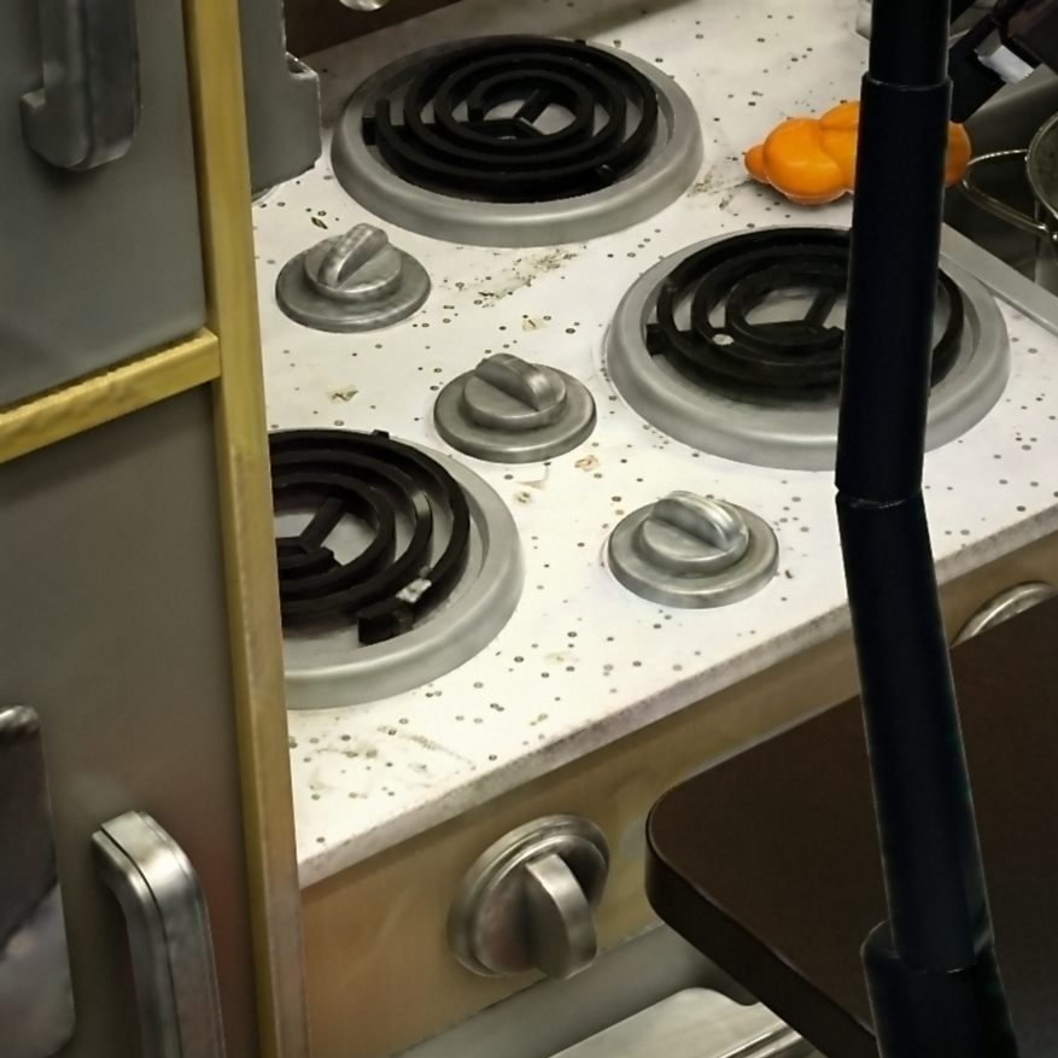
Question: How wide do my fingers need to spread to hold the hob knob @ (719, 529)?
A: 14.2 cm
B: 6.9 cm
C: 3.4 cm
Answer: C

Question: What depth would a depth sensor at the camera report for the hob knob @ (719, 529)?
A: 39.2 cm
B: 67.9 cm
C: 117.6 cm
Answer: C

Question: camera to the oven knob @ (550, 893) distance pls
A: 335.8 cm
B: 65.1 cm
C: 112.5 cm
D: 194.3 cm
Answer: C

